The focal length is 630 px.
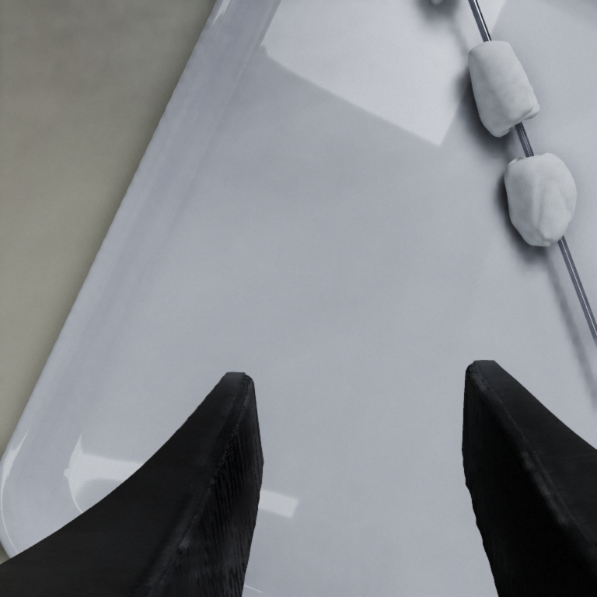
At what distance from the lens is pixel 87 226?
203mm

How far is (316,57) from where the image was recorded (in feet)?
0.69

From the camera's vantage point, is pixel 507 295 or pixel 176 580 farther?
pixel 507 295

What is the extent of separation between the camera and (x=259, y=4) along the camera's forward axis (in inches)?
8.08

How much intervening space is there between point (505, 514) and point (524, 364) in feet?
0.42

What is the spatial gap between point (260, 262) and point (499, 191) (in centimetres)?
8.5

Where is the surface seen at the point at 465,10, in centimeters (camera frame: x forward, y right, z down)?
(21.6, 5.7, -9.9)

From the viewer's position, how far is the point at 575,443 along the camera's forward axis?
0.279 feet

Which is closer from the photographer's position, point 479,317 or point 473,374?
point 473,374

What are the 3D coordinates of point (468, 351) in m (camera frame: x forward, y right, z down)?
(0.209, 0.057, 0.018)

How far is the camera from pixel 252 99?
0.676 ft

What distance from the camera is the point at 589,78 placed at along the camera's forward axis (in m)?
0.22

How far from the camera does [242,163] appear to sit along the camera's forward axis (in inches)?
8.05

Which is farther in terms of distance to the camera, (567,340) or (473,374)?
(567,340)

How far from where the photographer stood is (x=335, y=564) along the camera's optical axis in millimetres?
203

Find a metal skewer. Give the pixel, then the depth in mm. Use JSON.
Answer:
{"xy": [592, 323], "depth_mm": 207}

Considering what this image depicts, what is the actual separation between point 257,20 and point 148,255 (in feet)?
0.28
